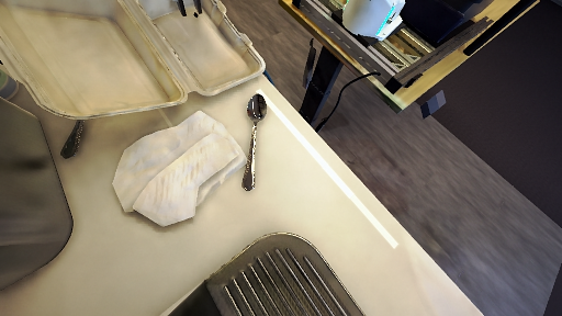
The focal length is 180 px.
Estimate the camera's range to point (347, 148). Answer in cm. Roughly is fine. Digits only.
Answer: 134
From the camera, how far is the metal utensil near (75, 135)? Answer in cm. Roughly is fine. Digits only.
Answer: 26
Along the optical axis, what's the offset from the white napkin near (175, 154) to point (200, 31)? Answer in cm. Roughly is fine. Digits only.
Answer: 9
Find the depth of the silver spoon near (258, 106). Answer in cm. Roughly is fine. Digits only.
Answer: 32
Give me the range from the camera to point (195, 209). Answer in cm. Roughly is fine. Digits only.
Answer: 25
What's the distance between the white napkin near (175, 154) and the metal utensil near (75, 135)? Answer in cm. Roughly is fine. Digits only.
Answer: 14
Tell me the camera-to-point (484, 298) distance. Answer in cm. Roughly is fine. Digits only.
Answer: 107
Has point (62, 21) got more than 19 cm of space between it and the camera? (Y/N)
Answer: Y
